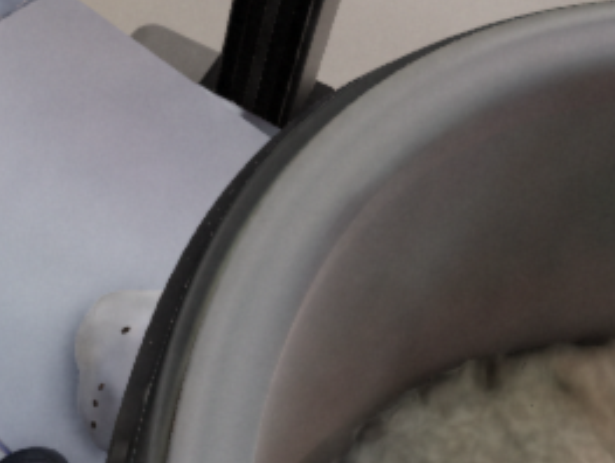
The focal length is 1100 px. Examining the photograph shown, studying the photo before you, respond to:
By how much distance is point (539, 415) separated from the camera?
1.513 ft

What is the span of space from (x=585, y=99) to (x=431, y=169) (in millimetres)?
59

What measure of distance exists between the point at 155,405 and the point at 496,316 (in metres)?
0.235

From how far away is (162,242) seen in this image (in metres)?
0.631

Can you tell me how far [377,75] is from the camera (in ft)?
0.996

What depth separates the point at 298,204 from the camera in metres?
0.269

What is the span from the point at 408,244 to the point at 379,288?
0.020m

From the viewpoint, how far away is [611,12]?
0.333m

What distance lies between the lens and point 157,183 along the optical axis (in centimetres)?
65.4

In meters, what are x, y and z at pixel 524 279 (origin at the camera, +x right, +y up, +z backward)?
(0.082, -0.018, -0.427)

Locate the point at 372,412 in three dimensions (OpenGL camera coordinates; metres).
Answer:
(0.027, -0.075, -0.470)

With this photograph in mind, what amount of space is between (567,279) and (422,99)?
161 millimetres

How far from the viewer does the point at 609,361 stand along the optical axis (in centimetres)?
46.6

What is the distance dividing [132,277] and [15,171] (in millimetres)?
99

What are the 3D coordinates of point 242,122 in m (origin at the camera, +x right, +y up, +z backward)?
(-0.042, 0.069, -0.694)

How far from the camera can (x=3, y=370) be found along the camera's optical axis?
1.859 ft

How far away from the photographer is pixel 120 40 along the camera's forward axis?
0.713m
